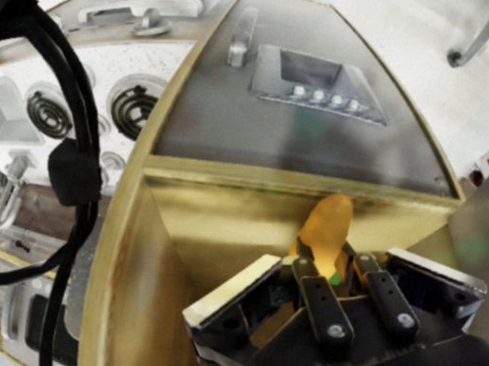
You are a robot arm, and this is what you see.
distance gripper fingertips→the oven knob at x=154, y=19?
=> Roughly 33.2 centimetres
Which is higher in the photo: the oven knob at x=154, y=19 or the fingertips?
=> The oven knob at x=154, y=19
